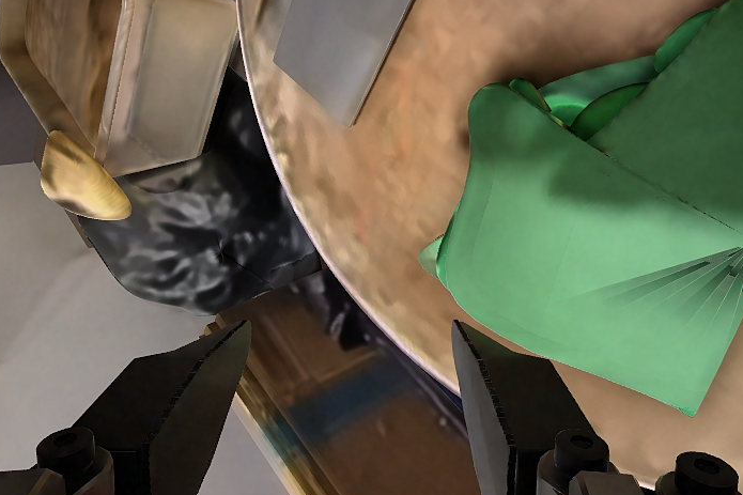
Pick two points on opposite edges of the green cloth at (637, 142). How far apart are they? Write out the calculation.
Actual size ~ 13.4 cm
Edge pixels: (537, 353), (701, 10)
Size in pixels = sqrt((701 - 537)**2 + (353 - 10)**2) = 380 px
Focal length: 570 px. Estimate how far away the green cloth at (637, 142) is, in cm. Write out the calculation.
Distance = focal length * actual size / size in pixels = 570 * 13.4 / 380 = 20.1 cm
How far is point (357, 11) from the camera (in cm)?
27.2
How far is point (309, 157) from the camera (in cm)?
31.5
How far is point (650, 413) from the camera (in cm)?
21.2
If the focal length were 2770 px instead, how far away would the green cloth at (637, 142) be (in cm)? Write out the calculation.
Distance = focal length * actual size / size in pixels = 2770 * 13.4 / 380 = 97.7 cm
